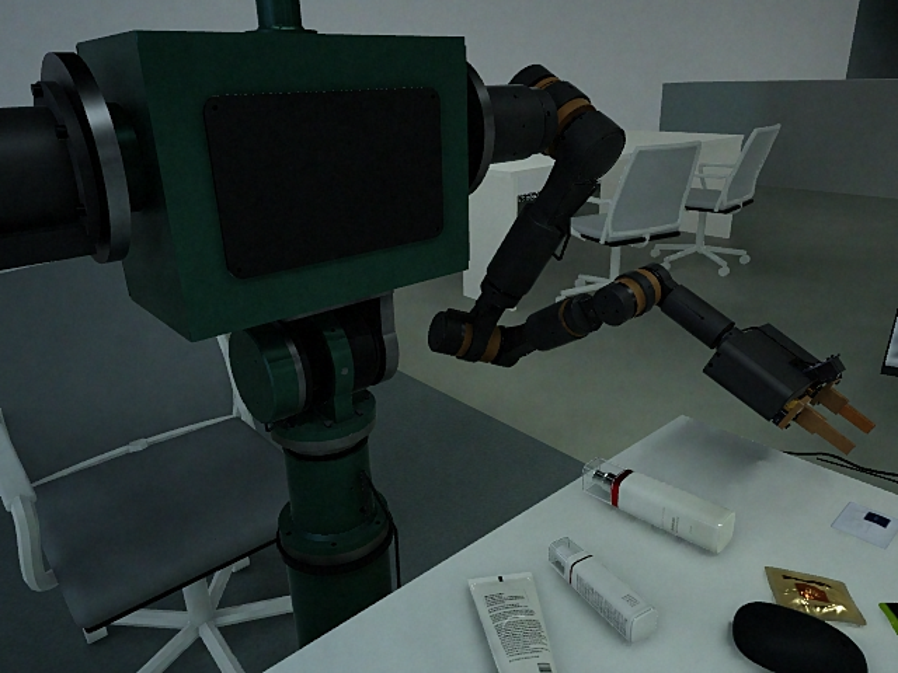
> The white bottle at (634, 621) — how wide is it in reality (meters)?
approx. 0.035 m
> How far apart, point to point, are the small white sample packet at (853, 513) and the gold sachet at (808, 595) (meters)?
approx. 0.165 m
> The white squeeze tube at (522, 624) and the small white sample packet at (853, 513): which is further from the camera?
the small white sample packet
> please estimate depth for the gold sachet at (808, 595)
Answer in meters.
approx. 0.603 m
